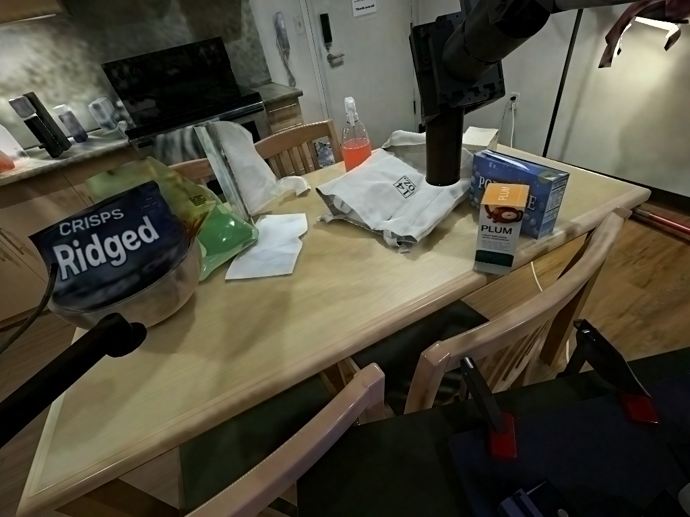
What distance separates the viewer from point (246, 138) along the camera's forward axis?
78.8cm

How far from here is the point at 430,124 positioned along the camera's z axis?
0.454m

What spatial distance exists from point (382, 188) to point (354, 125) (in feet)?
0.650

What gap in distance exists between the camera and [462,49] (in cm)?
32.2

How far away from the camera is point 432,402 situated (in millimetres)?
501

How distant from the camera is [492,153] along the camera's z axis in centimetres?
69.9

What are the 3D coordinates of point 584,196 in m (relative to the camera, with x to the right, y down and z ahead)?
(0.573, -0.149, 0.744)

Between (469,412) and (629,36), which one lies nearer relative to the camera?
(469,412)

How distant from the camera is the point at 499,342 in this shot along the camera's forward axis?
1.319ft

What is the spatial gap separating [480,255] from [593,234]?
0.190m

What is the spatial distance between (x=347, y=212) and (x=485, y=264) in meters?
0.372

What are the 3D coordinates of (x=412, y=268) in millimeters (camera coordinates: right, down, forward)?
(141, 22, 652)

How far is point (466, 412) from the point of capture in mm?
381

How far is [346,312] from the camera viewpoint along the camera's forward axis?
1.936 feet

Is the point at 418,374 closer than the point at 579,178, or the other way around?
the point at 418,374

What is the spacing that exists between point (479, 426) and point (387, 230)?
442 mm

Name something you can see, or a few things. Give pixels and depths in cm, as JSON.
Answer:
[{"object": "dark blue snack bag", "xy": [112, 266], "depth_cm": 48.8}, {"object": "tea carton", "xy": [498, 225], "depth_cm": 56.4}, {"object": "white paper sheet", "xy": [287, 230], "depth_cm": 84.8}]

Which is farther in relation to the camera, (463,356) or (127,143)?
(127,143)
